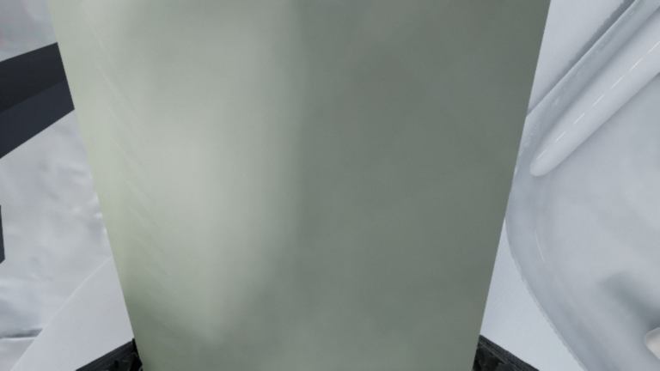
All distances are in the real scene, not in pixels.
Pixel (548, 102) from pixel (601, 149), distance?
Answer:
~0.043 m.
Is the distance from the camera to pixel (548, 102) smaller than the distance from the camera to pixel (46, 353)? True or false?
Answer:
True.
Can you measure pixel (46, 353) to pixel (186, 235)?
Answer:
~0.624 m.
